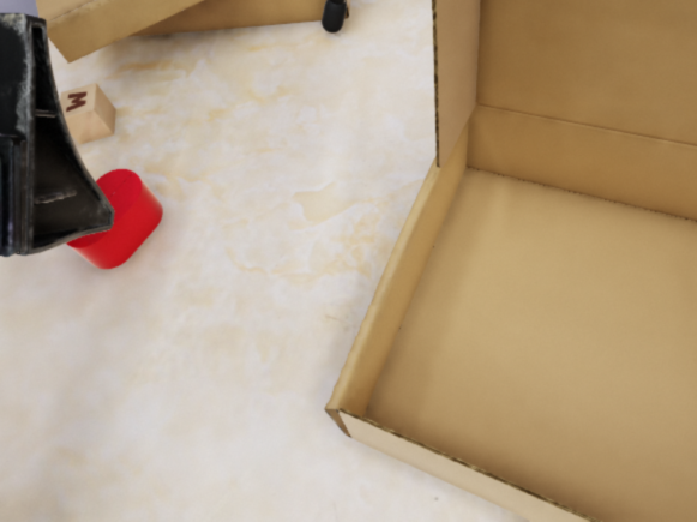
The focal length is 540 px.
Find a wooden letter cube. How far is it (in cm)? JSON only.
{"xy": [97, 120], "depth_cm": 41.7}
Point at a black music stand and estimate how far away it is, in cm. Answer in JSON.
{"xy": [334, 17], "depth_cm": 42.0}
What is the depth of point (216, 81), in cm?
44.1
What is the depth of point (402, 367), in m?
0.294
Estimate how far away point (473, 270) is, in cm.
31.3
